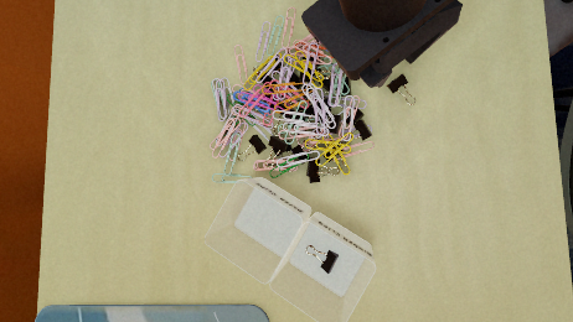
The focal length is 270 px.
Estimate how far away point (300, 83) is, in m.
0.286
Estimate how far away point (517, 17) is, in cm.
27.9
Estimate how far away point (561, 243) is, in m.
0.258
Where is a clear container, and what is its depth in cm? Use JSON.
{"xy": [244, 238], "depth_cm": 28.8}
